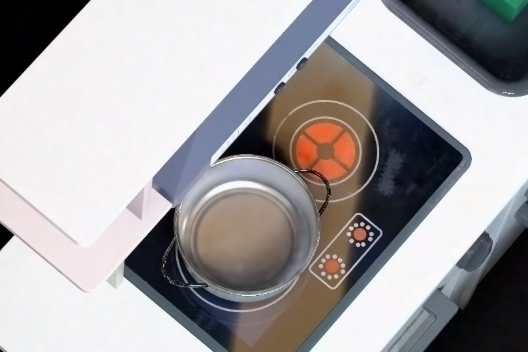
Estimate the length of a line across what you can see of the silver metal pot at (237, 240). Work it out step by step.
Real size ≈ 12.3 cm
Edges: (226, 299), (265, 156)
Apparent size = √((265 − 226)² + (299 − 156)²) = 148 px
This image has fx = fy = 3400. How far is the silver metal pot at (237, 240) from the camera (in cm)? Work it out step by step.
Depth = focal length × real size / apparent size = 3400 × 12.3 / 148 = 282.6 cm
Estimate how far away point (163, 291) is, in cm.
283.1
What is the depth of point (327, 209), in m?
2.868
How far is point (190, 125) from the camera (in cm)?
246.7
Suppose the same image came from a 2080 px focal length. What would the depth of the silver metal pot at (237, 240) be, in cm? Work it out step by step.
Depth = focal length × real size / apparent size = 2080 × 12.3 / 148 = 172.9 cm
